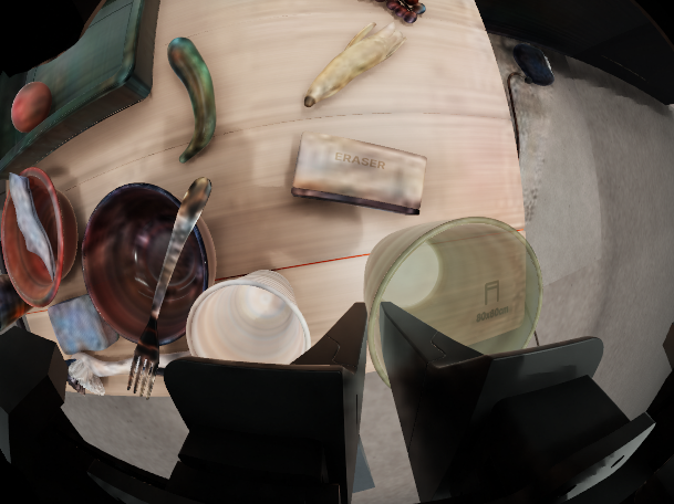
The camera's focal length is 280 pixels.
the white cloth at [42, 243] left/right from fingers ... Left: 15.1 inches
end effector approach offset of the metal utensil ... 3.4 inches
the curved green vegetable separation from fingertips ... 11.0 inches
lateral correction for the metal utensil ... Left
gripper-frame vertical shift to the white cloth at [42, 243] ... Up: 0.7 inches
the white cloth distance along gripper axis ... 3.5 inches
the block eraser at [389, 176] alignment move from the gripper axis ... Right: 1.2 inches, up: 2.0 inches
